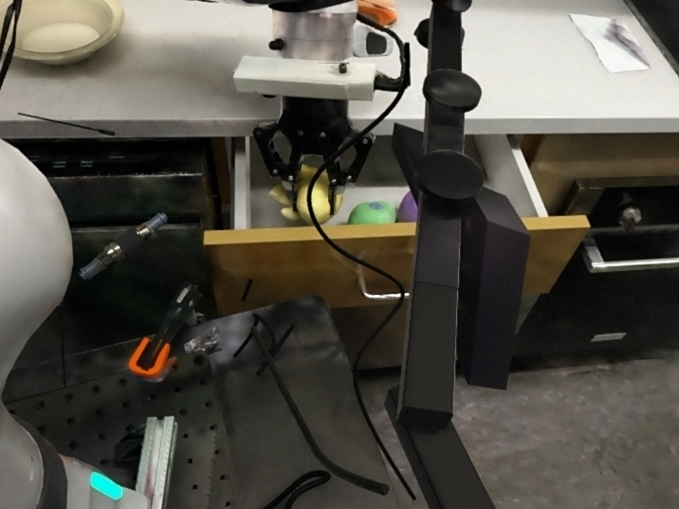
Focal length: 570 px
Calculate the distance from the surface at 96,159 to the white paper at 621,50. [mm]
Around 760 mm, point to point.
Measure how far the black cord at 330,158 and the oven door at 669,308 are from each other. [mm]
Straight line: 1067 mm.
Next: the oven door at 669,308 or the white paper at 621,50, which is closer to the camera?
I'd say the white paper.
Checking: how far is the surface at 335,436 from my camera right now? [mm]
Roughly 604 mm from the viewpoint.
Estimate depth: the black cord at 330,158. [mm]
Close to 474 mm.
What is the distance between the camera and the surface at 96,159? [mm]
Roughly 717 mm.
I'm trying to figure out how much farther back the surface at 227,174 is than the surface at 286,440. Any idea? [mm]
About 212 mm.
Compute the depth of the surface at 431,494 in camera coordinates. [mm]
243 mm or so.
